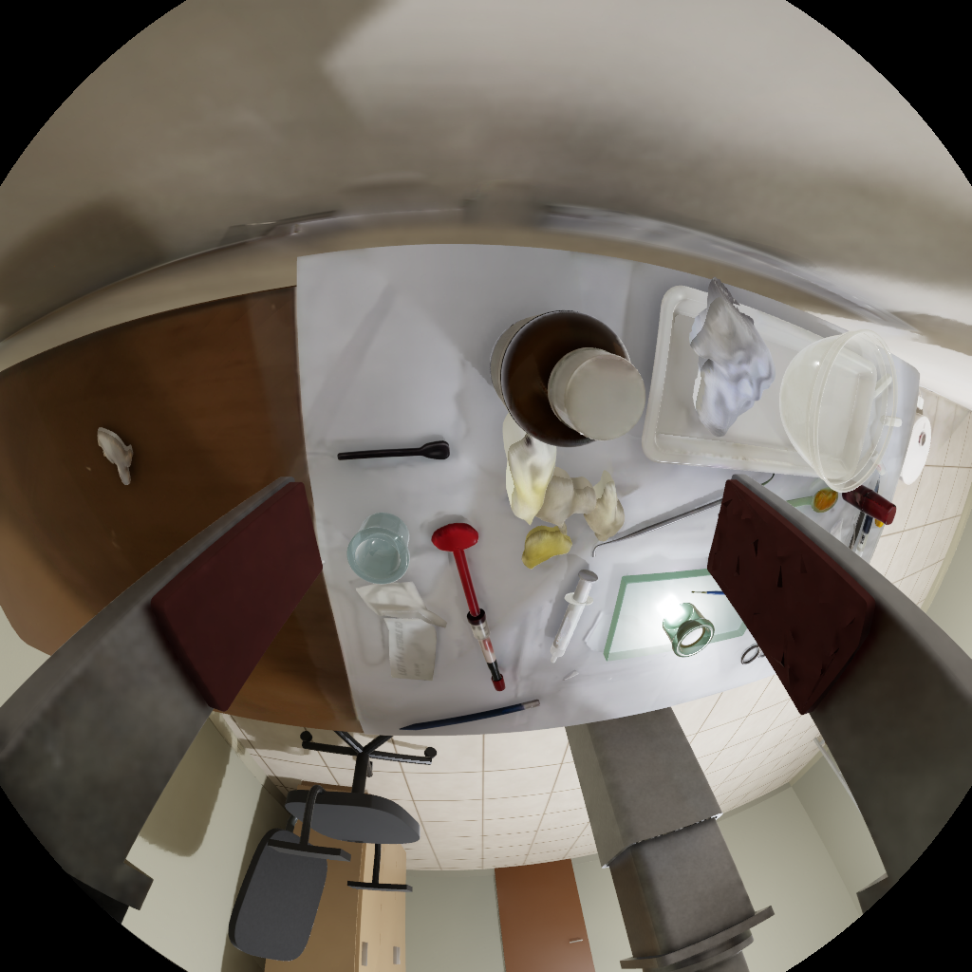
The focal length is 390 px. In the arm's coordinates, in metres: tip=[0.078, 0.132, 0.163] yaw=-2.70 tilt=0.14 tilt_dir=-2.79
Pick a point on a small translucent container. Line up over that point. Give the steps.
Small translucent container: pixel (383, 551)
Where the gripper would land: (474, 399)
Gap right in the image ≈ -0.059 m
Gap up in the image ≈ -0.086 m
Image right, in the arm's axes = (cos(yaw), sin(yaw)) = (cos(-2.70), sin(-2.70)) = (-0.904, -0.427)
Image up, in the arm's axes = (-sin(yaw), cos(yaw)) = (0.427, -0.904)
Move = gap right × image right + gap up × image up = -0.059 × (-0.904, -0.427) + (-0.086) × (0.427, -0.904) = (0.017, 0.103) m
New position = tip + move = (0.078, 0.132) + (0.017, 0.103) = (0.095, 0.235) m
Length of the move = √(0.017² + 0.103²) = 0.104 m
Lined up before the move (within 0.02 m)? 0.104 ≥ 0.02, so no
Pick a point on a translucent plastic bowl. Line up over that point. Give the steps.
Translucent plastic bowl: pixel (841, 447)
Where the gripper would land: (474, 399)
Gap right in the image ≈ 0.271 m
Gap up in the image ≈ -0.025 m
Image right, in the arm's axes = (cos(yaw), sin(yaw)) = (cos(-2.70), sin(-2.70)) = (-0.904, -0.427)
Image up, in the arm's axes = (-sin(yaw), cos(yaw)) = (0.427, -0.904)
Move = gap right × image right + gap up × image up = 0.271 × (-0.904, -0.427) + (-0.025) × (0.427, -0.904) = (-0.256, -0.093) m
New position = tip + move = (0.078, 0.132) + (-0.256, -0.093) = (-0.178, 0.039) m
Length of the move = √((-0.256)² + (-0.093)²) = 0.272 m
Lined up before the move (within 0.02 m)? 0.272 ≥ 0.02, so no
